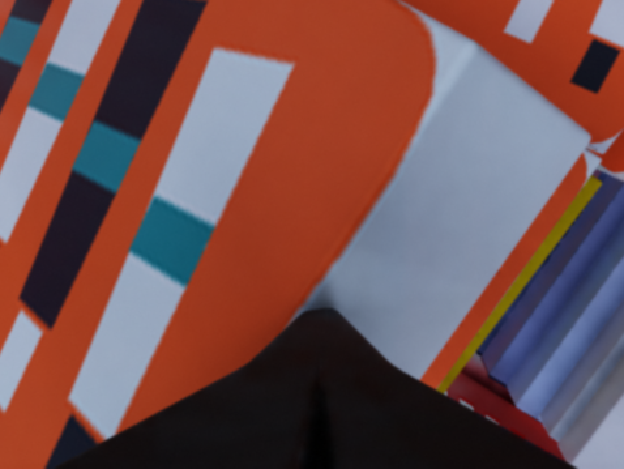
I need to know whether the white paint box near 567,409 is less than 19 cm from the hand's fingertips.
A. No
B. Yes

A

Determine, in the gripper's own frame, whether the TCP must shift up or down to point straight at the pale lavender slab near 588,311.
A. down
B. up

A

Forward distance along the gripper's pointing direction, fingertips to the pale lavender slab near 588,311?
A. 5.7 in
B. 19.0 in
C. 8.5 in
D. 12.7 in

C

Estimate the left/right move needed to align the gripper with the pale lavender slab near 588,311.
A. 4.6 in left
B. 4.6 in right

B

